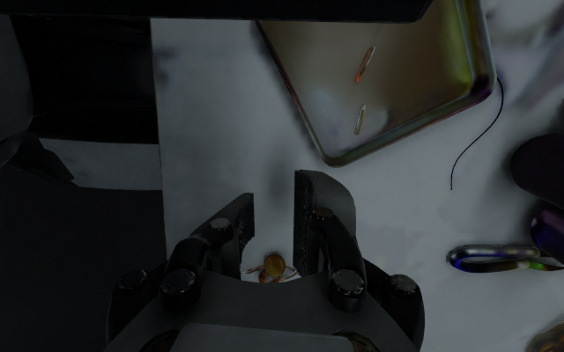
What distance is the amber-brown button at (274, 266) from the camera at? roughly 21.2 centimetres
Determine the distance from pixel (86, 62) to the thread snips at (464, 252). roughly 71.6 centimetres
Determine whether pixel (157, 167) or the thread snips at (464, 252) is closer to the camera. the thread snips at (464, 252)
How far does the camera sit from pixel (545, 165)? roughly 15.7 centimetres
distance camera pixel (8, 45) roughly 17.6 centimetres
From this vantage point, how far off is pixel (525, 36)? roughly 15.6 centimetres
